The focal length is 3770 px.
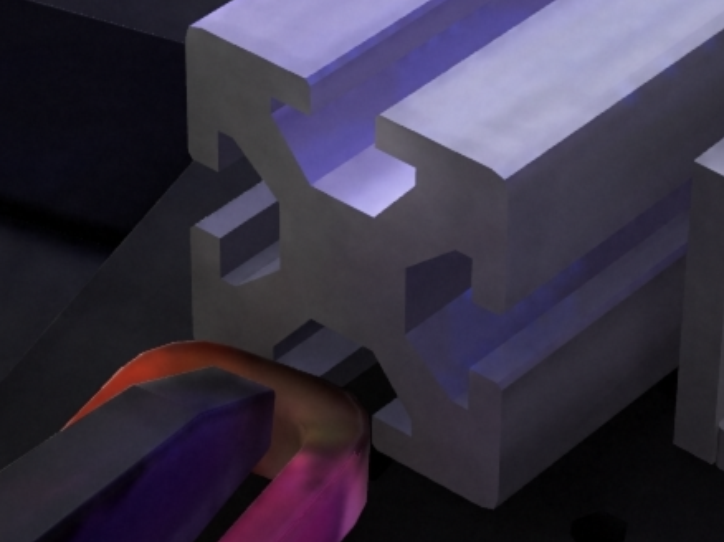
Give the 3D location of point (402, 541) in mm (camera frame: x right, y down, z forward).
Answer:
(4, 26, 369)

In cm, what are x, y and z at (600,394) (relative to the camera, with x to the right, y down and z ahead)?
(2.4, 1.2, 37.1)

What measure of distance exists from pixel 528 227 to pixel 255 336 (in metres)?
0.041

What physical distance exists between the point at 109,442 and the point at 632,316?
58mm

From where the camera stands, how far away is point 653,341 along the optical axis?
14.79 inches

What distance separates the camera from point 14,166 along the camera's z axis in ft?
1.434

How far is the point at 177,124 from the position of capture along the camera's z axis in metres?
0.444

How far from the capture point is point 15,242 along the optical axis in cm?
43.0

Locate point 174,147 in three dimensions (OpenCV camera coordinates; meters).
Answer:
(-0.022, -0.014, 0.440)

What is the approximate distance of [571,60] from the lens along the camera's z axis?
1.170 ft

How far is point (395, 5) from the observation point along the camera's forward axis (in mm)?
364

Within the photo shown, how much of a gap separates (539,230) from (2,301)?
3.61 inches

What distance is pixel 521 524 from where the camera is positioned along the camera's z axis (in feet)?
1.218

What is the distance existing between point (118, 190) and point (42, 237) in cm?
1.0

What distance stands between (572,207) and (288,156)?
0.029 metres

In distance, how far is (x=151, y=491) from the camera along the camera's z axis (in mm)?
344

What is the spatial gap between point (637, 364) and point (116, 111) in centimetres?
9.5

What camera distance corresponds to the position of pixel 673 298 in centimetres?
37.5
